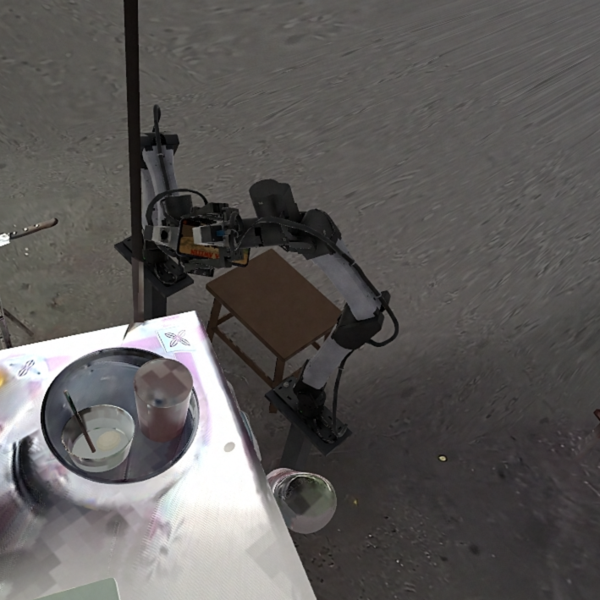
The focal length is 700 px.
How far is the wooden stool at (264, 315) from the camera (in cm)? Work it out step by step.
Physical size: about 31.5 cm
Endpoints: (233, 351), (301, 275)
Size in the image = sqrt((301 - 233)^2 + (351 - 275)^2) = 102 px
Distance from the camera = focal length * physical size / size in the image = 700 * 31.5 / 102 = 216.2 cm
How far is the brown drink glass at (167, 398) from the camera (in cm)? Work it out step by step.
Physical size: about 9.2 cm
Endpoints: (136, 403), (190, 396)
Size in the image = sqrt((190 - 136)^2 + (403 - 396)^2) = 54 px
Distance from the camera = focal length * physical size / size in the image = 700 * 9.2 / 54 = 119.3 cm
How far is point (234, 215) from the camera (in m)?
1.292
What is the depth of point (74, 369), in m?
1.321
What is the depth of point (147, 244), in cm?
181.6
